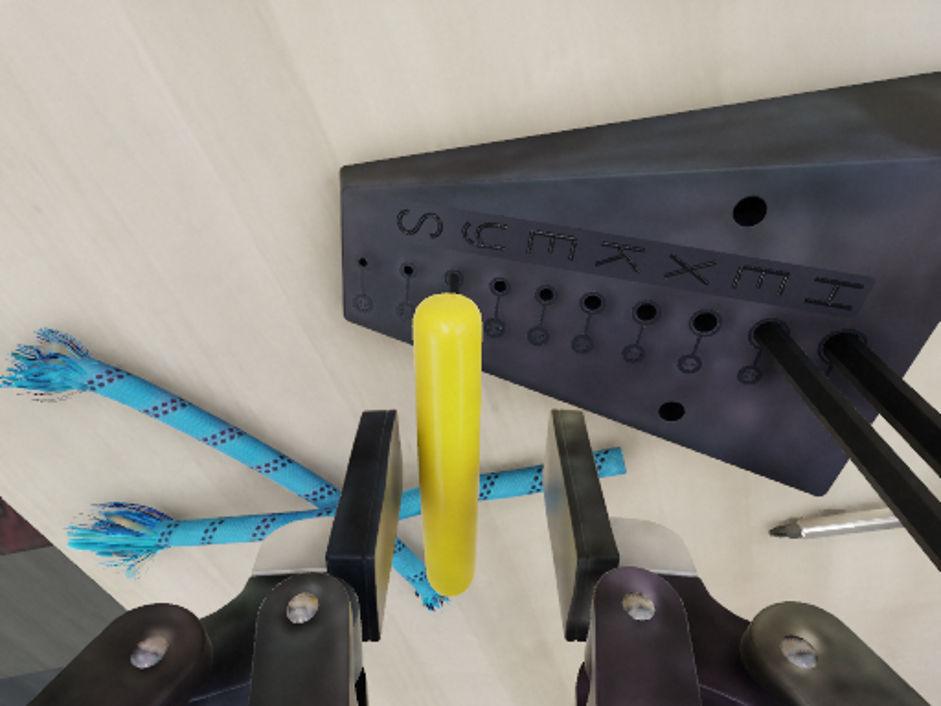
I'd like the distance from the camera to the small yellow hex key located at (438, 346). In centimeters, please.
9.4 cm, roughly.
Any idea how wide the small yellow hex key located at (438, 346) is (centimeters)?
About 1.2 cm across.
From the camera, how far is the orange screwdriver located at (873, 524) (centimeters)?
Somewhere near 27.7 cm.
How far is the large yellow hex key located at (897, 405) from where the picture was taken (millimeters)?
Depth: 152 mm.
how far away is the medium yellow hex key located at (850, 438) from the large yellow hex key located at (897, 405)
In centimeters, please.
Roughly 2.7 cm in a straight line.
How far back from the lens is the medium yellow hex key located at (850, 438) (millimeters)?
I'd estimate 139 mm.
